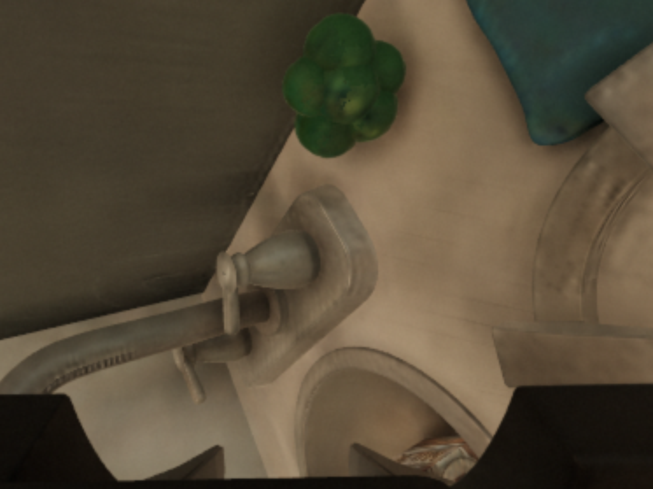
Of the tap handle at x=284, y=251 and pixel x=484, y=167, which one is farther from the camera? Answer: tap handle at x=284, y=251
the depth at the spout at x=46, y=372 in inches? Leave out the unit. Answer: 6.8
which is deeper pixel x=440, y=370 or pixel x=91, y=428 Answer: pixel x=91, y=428
